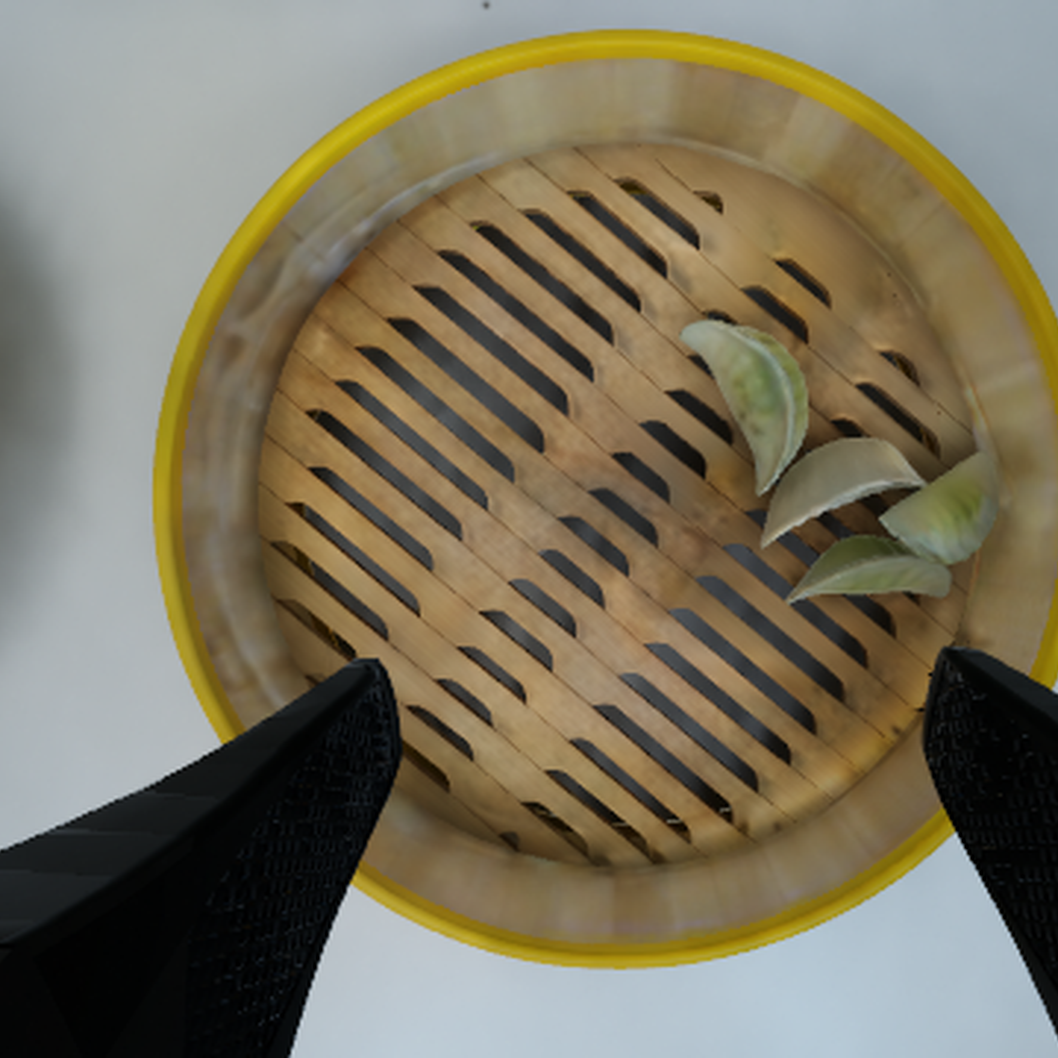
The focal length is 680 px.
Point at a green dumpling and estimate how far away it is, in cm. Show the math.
Location: (771, 377)
Edge pixels: (724, 323), (791, 458)
Apparent span = sqrt((791 - 724)**2 + (458 - 323)**2) = 151 px
Real span ~ 4.6 cm
Distance = focal length * real span / apparent span = 680 * 4.6 / 151 = 20.7 cm
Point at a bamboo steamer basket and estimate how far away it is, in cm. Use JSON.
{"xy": [985, 377], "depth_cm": 21.5}
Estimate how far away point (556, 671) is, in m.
0.23
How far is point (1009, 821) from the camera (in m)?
0.09
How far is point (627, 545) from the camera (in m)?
0.23
